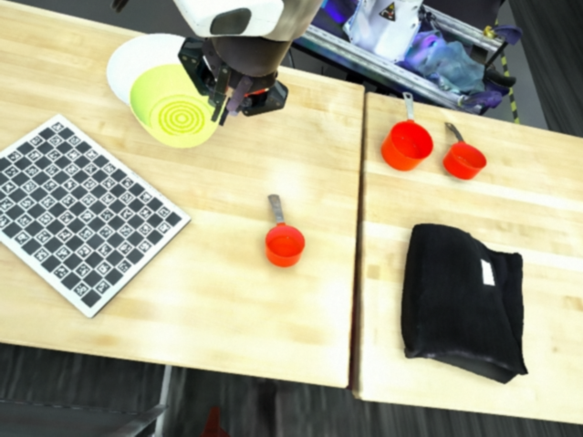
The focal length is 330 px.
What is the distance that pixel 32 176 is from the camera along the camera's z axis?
0.52 m

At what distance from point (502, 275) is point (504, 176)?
24.2 cm

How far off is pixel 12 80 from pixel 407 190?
0.74 meters

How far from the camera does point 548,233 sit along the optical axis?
65.9cm

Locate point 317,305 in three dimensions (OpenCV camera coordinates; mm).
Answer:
(41, 139, 527)

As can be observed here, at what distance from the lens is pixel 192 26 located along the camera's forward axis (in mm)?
241

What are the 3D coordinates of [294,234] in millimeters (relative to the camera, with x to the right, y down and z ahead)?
(4, 27, 545)

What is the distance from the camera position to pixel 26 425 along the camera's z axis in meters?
0.67

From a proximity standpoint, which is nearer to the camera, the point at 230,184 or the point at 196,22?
the point at 196,22

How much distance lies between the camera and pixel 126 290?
487mm

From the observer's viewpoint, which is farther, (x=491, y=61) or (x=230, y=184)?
(x=491, y=61)

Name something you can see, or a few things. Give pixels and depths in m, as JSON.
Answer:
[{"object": "black folded cloth", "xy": [472, 287], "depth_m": 0.527}, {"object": "red measuring cup", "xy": [471, 159], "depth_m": 0.679}]

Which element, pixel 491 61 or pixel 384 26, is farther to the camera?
pixel 491 61

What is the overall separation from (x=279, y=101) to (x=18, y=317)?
1.490 ft

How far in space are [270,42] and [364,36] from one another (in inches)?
23.29

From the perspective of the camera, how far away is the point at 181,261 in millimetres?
516

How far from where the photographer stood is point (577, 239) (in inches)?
26.19

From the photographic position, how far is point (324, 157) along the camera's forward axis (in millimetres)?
635
